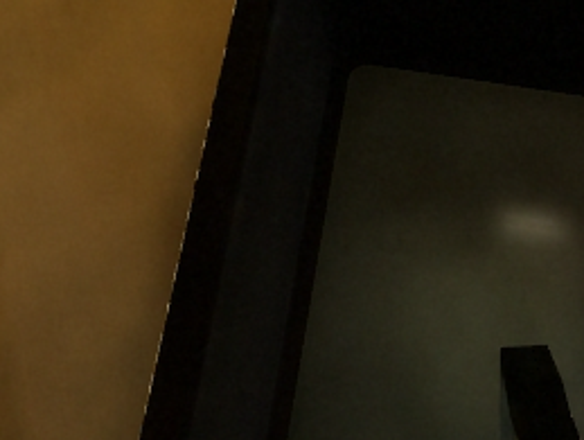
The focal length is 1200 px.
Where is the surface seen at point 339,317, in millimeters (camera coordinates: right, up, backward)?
(10, -20, -247)

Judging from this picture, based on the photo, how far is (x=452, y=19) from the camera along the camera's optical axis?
0.257 meters

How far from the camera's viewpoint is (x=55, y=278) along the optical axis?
256 millimetres

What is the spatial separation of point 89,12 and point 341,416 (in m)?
0.113

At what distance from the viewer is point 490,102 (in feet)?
0.876

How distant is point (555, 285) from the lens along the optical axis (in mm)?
249

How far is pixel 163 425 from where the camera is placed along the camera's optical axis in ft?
0.630

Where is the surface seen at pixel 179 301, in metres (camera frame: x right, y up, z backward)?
(-0.018, -0.013, -0.200)

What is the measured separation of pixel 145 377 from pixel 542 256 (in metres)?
0.086

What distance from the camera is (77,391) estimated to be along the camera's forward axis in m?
0.246

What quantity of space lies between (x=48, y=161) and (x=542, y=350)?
0.141 m

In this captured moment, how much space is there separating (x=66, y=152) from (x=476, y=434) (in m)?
0.108

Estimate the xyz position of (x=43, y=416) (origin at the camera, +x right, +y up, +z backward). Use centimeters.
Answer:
(-4.9, -3.9, -24.5)

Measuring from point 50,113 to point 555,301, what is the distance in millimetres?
118

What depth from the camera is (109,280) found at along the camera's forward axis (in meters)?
0.256

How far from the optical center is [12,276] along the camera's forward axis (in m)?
0.257

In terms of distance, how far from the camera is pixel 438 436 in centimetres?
23.7

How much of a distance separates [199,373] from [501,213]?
3.48 inches
